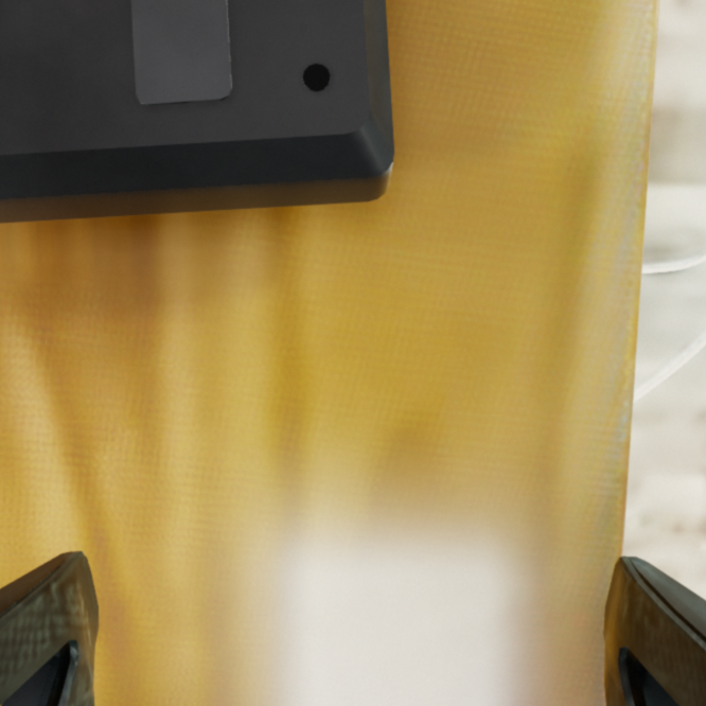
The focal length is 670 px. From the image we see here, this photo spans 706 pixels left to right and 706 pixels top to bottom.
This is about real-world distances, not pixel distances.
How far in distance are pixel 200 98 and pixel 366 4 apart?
0.118 ft

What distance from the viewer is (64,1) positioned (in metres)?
0.13

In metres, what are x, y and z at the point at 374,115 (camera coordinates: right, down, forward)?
(0.004, -0.045, 0.127)

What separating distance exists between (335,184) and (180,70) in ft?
0.12

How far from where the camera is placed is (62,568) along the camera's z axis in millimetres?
89

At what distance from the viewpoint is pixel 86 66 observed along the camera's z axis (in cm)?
12.8

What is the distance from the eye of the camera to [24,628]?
0.08 m

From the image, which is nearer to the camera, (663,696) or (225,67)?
(663,696)

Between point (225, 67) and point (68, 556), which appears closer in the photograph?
point (68, 556)

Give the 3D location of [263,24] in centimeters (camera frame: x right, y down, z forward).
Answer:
(-1.7, -6.2, 12.7)

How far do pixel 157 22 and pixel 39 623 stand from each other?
10.6 centimetres

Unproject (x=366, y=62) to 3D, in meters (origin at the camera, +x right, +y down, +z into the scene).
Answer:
(0.003, -0.054, 0.126)

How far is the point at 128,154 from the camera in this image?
128 millimetres

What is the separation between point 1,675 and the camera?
0.239ft

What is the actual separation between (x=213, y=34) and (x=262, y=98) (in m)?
0.01

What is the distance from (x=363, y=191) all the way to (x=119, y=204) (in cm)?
5.1

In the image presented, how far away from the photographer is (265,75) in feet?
0.41

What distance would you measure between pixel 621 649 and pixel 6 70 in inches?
5.65

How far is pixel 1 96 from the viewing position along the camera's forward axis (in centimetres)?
12.8

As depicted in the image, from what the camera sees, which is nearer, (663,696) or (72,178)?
(663,696)

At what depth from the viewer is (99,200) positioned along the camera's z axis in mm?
138
